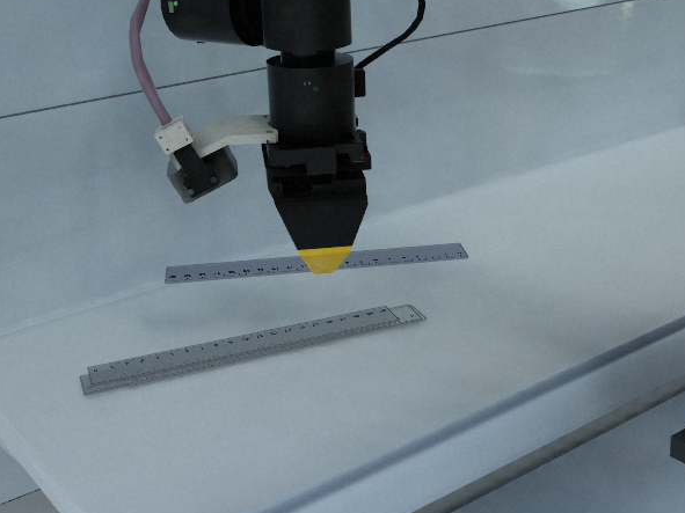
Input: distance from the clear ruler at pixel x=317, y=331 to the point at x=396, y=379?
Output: About 81 millimeters, straight-line.
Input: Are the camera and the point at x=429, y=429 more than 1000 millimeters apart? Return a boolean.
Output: False
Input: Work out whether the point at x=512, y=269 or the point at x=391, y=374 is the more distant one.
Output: The point at x=512, y=269 is further away.
